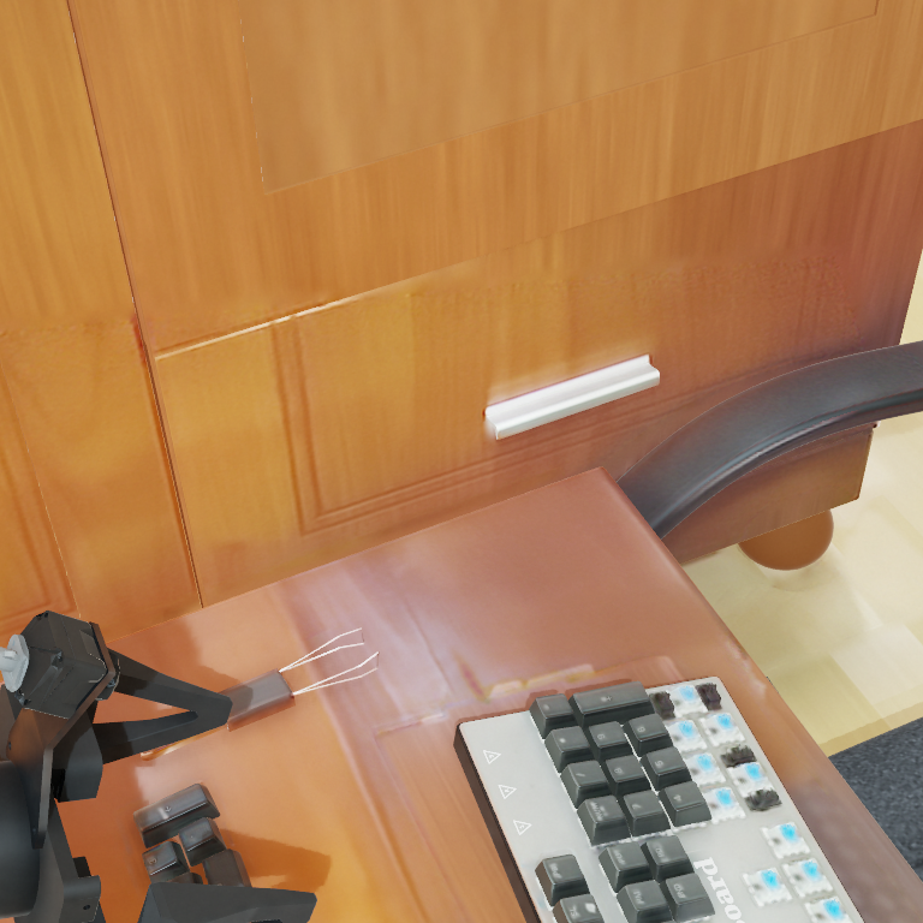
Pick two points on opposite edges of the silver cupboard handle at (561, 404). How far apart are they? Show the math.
True size ≈ 10.6 cm
Edges: (494, 427), (659, 372)
Apparent size = √((659 − 494)² + (427 − 372)²) = 174 px
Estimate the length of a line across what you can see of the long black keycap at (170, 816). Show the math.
True size ≈ 3.7 cm
Edges: (138, 831), (212, 797)
Apparent size = √((212 − 138)² + (831 − 797)²) = 81 px
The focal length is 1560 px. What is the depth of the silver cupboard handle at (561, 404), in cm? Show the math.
Distance = focal length × true size / apparent size = 1560 × 10.6 / 174 = 95.0 cm
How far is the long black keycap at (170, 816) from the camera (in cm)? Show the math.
Distance = focal length × true size / apparent size = 1560 × 3.7 / 81 = 71.3 cm
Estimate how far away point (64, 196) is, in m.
0.701
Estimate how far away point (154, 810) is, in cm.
72.5
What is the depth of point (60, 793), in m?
0.578
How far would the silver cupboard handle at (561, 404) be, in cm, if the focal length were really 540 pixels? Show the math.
Distance = focal length × true size / apparent size = 540 × 10.6 / 174 = 32.9 cm
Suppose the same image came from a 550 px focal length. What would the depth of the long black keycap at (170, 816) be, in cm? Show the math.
Distance = focal length × true size / apparent size = 550 × 3.7 / 81 = 25.1 cm
